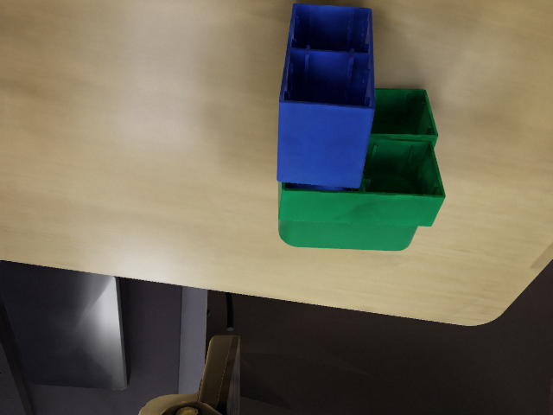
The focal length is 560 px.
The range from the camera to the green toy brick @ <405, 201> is 0.22 metres.
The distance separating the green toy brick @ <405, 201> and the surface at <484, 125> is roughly 0.08 metres.
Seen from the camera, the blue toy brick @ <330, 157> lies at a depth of 0.20 metres.
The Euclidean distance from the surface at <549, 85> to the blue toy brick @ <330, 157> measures 0.12 metres.
